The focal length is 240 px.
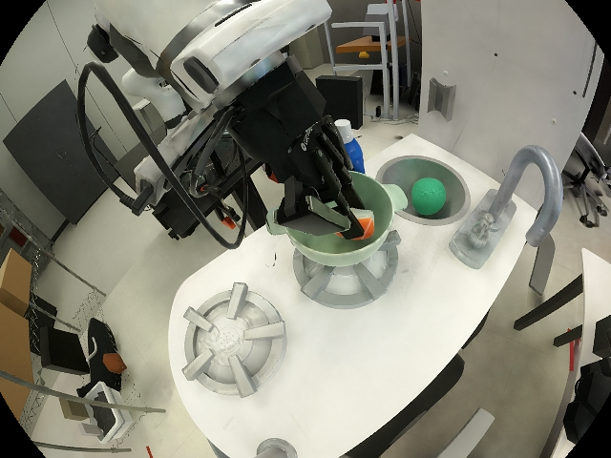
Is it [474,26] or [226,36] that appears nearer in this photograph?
[226,36]

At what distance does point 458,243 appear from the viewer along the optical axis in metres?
0.258

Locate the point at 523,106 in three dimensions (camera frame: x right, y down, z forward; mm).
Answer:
(316, -177, 208)

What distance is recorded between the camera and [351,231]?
233 mm

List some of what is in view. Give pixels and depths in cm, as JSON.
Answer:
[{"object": "tap spout", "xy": [554, 211], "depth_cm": 12.5}, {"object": "tap knob", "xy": [475, 232], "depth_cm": 23.5}]

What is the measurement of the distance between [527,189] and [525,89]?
0.549 feet

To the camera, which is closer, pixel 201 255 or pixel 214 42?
pixel 214 42

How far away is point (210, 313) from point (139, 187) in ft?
0.624

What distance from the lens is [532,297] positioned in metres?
0.866

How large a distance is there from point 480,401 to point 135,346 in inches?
78.86

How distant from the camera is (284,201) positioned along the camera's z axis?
0.163m

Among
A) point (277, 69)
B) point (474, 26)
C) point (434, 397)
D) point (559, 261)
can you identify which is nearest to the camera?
point (277, 69)

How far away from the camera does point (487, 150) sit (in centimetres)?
31.2

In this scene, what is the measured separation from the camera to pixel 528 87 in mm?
183

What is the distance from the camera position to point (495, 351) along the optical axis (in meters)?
0.789

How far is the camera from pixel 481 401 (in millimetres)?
672

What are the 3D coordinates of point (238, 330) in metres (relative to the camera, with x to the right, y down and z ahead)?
(-0.076, 0.114, 0.245)

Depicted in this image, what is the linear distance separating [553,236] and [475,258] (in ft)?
5.536
